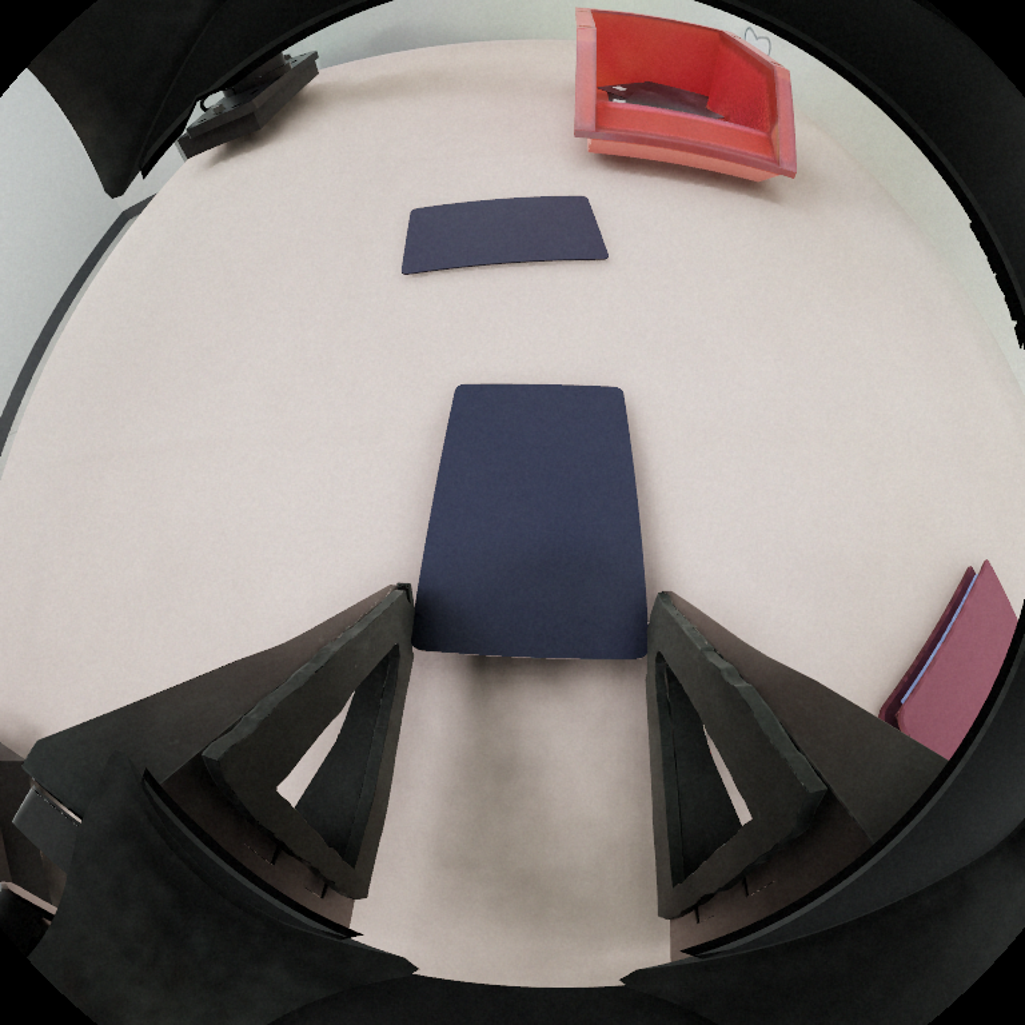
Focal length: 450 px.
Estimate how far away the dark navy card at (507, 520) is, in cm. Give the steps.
Physical span ≈ 5.4 cm
Opposite edges: (429, 519), (640, 523)
Span in the image = √((640 − 429)² + (523 − 519)²) = 211 px
Distance from the camera = focal length × physical span ÷ span in the image = 450 × 5.4 ÷ 211 = 11.5 cm
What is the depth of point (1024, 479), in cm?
12.4
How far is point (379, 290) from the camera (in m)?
0.165
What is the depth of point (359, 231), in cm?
18.3
